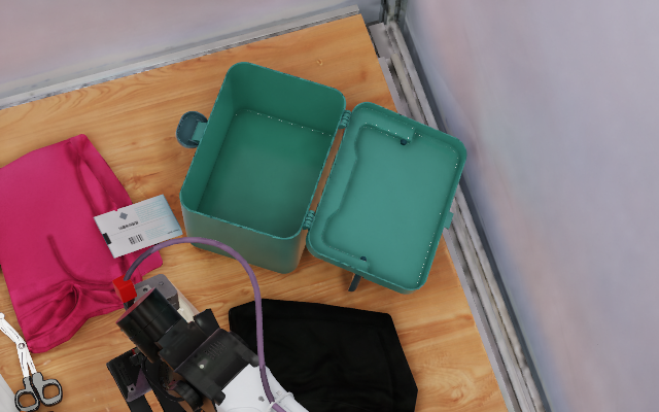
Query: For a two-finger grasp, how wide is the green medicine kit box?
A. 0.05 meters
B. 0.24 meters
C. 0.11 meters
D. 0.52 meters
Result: B.
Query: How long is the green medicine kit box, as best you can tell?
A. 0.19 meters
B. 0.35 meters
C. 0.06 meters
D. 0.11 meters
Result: B.
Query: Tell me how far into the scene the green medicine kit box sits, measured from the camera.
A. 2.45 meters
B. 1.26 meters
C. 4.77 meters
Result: A.
